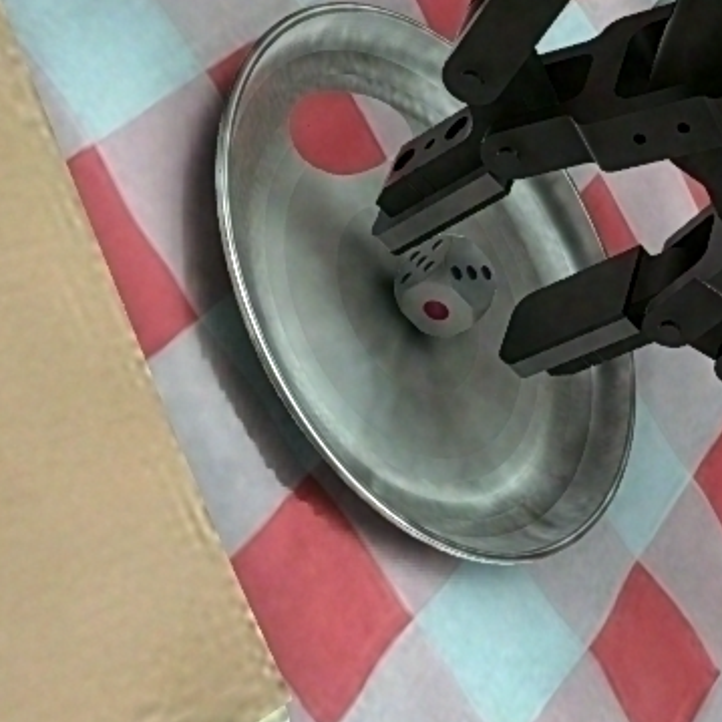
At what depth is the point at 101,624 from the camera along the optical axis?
296mm

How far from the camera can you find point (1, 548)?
11.34 inches

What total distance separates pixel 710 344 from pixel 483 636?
0.09m

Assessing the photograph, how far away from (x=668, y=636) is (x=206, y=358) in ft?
0.51

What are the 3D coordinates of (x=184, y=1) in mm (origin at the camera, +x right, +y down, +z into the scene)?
(-38, -78, 378)

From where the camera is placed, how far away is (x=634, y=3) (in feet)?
1.73

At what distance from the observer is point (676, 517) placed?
453mm

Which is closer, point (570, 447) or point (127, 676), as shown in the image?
point (127, 676)

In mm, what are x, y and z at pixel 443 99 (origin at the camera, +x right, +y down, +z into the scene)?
(21, -66, 430)

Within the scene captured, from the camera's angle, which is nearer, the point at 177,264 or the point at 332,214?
the point at 177,264

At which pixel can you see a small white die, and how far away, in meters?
[453, 264], 0.387 meters

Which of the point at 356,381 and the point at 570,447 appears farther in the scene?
the point at 570,447

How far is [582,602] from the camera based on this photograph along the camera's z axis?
0.41m

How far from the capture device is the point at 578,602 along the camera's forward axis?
41.0 cm

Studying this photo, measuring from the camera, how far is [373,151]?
410 mm

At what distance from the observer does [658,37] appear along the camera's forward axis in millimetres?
335

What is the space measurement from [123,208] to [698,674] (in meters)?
0.20

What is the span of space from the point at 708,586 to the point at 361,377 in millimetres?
131
